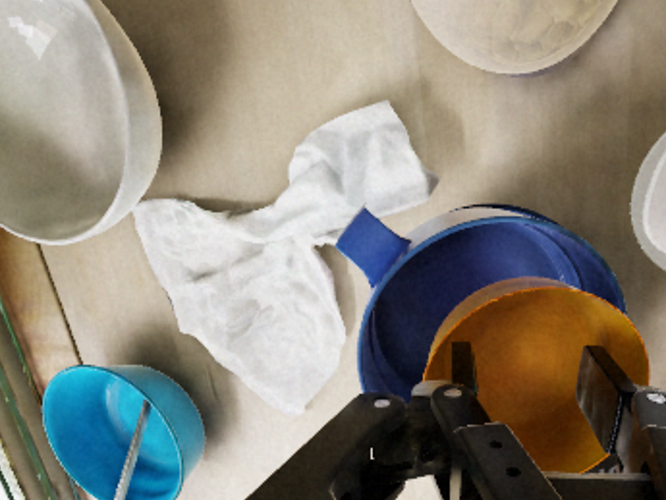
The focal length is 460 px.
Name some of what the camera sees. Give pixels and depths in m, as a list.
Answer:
- white crumpled cloth [232, 280]: 0.319 m
- grey bowl [29, 49]: 0.351 m

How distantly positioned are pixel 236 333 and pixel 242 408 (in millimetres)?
61

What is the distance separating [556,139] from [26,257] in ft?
1.475

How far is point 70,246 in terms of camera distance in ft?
1.272

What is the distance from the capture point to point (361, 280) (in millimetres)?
283

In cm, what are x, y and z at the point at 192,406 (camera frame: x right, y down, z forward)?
(-9.3, 11.5, 34.7)

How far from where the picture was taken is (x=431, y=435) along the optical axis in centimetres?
10.6

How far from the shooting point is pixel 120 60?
10.77 inches

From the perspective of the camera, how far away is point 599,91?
213 mm

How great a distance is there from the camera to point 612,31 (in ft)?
0.687

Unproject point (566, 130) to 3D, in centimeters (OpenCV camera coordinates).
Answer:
(11.6, -5.7, 22.1)

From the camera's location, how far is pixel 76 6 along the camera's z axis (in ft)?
1.059

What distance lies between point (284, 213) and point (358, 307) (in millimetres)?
66

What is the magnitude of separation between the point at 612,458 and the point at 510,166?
0.156 metres

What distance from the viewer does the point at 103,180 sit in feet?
1.141
